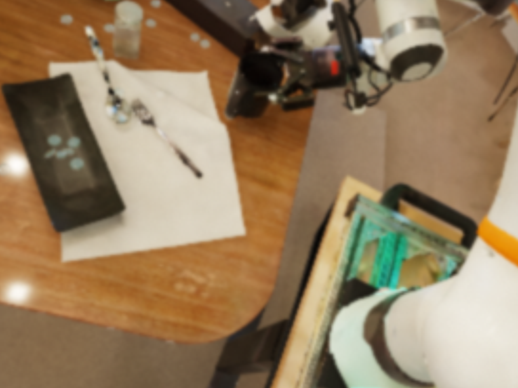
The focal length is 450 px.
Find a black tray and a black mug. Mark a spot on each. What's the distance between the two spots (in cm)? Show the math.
Black tray: pixel (40, 113), depth ≈ 71.5 cm
Black mug: pixel (246, 82), depth ≈ 75.5 cm
Difference in the image plane ≈ 32.8 cm
Depth difference = 75.5 - 71.5 = 4.0 cm
Total distance = sqrt(difference in the image plane^2 + depth difference^2) = sqrt(32.8^2 + 4.0^2) = 33.0 cm
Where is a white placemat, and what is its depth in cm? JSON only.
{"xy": [191, 212], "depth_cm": 76.0}
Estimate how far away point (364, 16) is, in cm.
236.8
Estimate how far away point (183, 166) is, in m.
0.787
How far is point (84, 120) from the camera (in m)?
0.731
